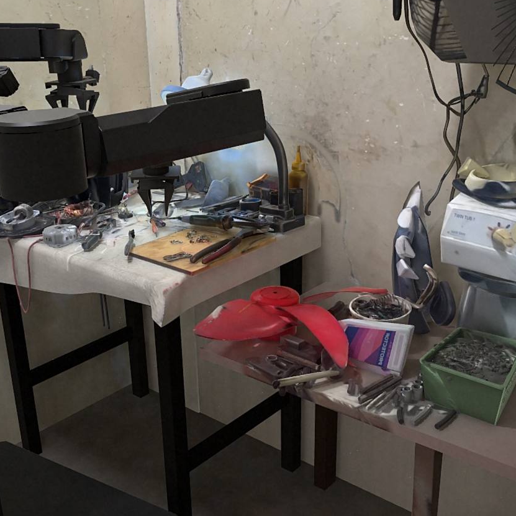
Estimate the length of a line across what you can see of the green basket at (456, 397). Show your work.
Real size ≈ 14.6 cm
Edge pixels: (424, 355), (514, 385)
Size in pixels = √((514 − 424)² + (385 − 355)²) = 95 px
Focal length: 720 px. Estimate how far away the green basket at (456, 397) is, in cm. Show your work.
Depth = focal length × real size / size in pixels = 720 × 14.6 / 95 = 110.7 cm
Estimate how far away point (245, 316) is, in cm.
134.5
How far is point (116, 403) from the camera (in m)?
2.218
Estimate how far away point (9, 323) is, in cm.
182.1
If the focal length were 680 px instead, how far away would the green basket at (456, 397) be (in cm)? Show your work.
Depth = focal length × real size / size in pixels = 680 × 14.6 / 95 = 104.5 cm
